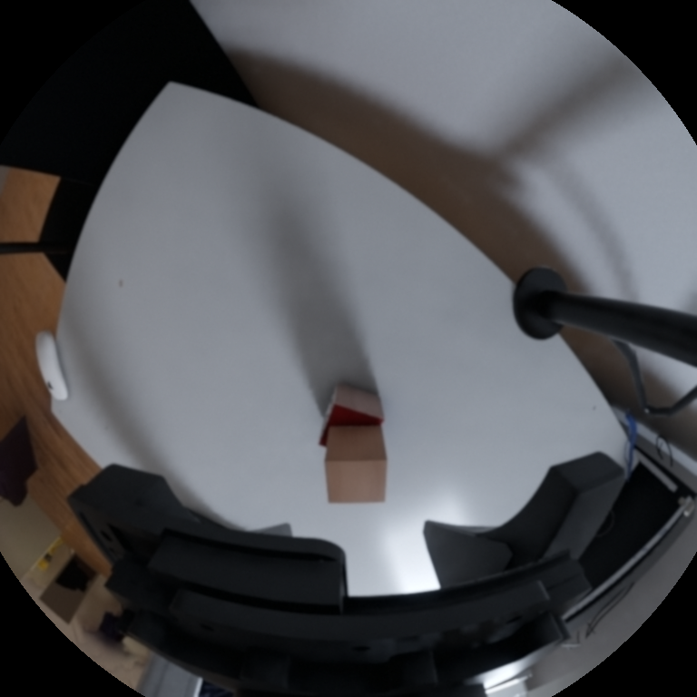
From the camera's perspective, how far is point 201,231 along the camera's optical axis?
208 mm

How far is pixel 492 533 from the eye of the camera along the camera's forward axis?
0.06 m

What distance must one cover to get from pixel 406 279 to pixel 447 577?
0.664 ft

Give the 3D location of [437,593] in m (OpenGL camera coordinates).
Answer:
(0.013, -0.036, -0.028)

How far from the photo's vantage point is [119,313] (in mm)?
227

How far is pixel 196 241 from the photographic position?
21.1cm

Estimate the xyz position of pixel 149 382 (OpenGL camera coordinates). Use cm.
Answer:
(-21.5, -3.7, -24.5)

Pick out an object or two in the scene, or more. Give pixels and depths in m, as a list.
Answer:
- wooden cube (348, 465): 0.159 m
- white computer mouse (56, 379): 0.236 m
- toy cube (356, 401): 0.212 m

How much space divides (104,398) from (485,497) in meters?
0.49

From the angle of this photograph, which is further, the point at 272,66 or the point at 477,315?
the point at 272,66

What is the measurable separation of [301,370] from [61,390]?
0.38 metres

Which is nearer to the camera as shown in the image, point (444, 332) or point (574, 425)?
point (444, 332)

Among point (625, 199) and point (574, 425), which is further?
point (574, 425)

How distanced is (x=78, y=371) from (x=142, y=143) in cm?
29.6

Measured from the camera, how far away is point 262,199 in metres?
0.20

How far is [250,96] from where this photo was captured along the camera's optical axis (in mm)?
352

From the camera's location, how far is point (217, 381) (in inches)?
9.50

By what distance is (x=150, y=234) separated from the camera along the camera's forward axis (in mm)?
208
